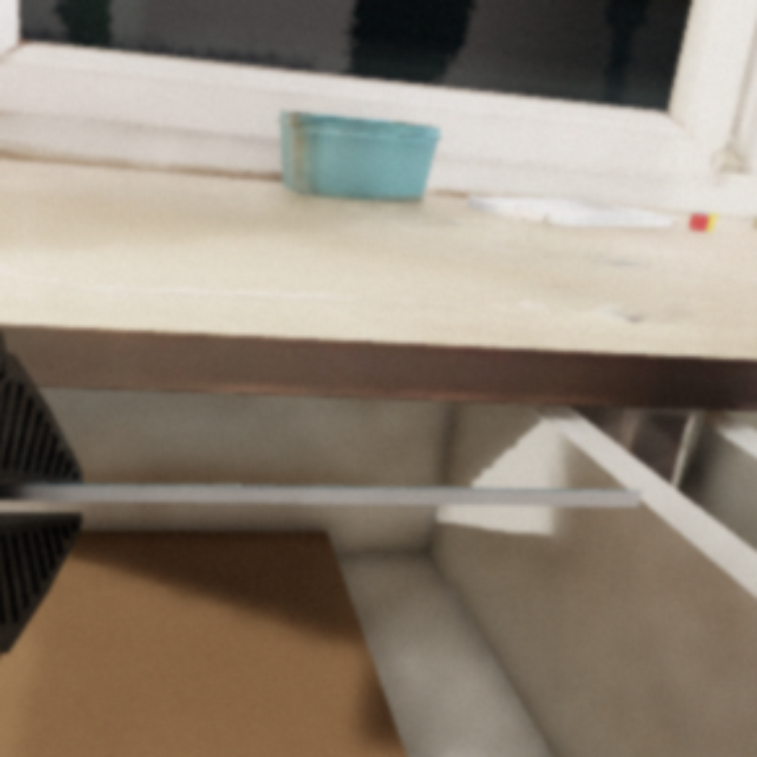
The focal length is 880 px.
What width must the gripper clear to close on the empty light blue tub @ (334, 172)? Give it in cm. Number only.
6.7
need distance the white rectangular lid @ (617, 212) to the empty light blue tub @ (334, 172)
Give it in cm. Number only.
30.4
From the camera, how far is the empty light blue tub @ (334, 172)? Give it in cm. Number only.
74.2
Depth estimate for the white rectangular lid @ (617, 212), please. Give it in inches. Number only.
34.0
